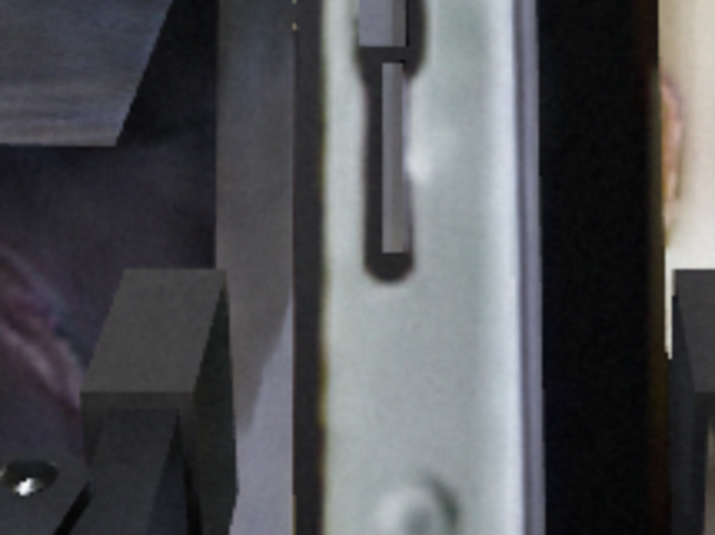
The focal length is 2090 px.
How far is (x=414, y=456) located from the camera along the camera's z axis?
0.404ft

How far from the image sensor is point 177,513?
12.9 centimetres

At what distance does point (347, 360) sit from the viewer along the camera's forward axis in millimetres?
123

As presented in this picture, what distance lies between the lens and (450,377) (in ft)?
0.407

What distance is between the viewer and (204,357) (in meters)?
0.133

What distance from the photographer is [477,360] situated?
0.408 ft

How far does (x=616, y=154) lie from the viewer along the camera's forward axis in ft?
0.397

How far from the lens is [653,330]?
4.74 inches

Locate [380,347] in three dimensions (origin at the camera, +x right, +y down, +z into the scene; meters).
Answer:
(0.001, 0.005, 0.124)

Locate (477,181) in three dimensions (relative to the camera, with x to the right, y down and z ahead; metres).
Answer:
(0.007, -0.005, 0.126)

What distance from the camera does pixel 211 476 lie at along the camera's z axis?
13.7 cm

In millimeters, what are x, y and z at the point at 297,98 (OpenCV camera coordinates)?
(-4, -10, 124)
